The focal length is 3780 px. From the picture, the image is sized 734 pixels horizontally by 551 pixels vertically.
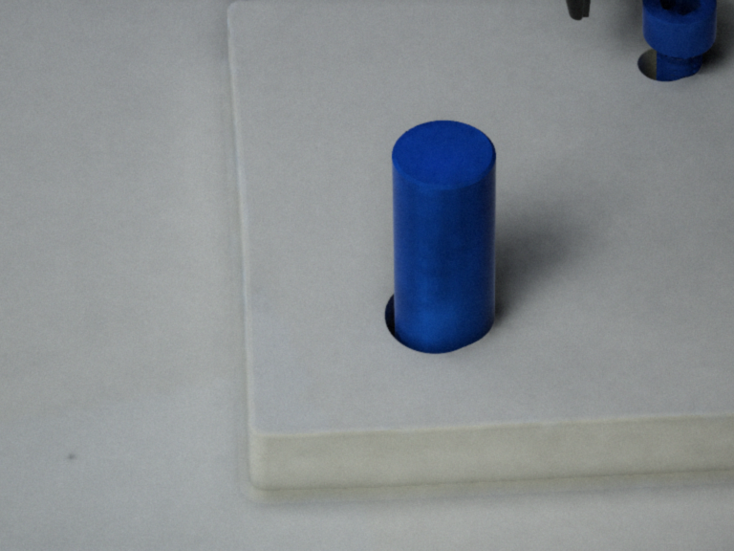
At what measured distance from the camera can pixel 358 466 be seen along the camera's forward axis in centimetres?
59.1

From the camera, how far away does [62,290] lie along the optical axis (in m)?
0.629

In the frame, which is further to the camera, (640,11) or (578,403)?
(640,11)

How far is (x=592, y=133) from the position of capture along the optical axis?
0.635 metres

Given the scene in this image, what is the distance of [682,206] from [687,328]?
0.029 metres

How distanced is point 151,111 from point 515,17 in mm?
66

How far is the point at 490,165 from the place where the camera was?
0.578 meters

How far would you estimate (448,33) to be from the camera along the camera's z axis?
25.75 inches

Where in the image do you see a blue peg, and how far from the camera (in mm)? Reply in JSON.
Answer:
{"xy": [433, 314], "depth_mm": 594}

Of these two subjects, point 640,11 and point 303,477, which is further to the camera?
point 640,11

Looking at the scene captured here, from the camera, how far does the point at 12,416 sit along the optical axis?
0.608m

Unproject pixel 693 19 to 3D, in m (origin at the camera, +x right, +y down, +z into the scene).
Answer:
(0.055, -0.043, 0.634)

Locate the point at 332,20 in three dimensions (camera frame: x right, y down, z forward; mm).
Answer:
(-6, -44, 657)

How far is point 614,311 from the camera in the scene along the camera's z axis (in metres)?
0.604

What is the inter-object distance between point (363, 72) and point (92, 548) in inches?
4.18

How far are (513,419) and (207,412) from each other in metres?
0.053

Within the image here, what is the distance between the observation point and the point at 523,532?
589 millimetres

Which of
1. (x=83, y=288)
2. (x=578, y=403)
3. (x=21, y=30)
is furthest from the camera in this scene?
(x=21, y=30)
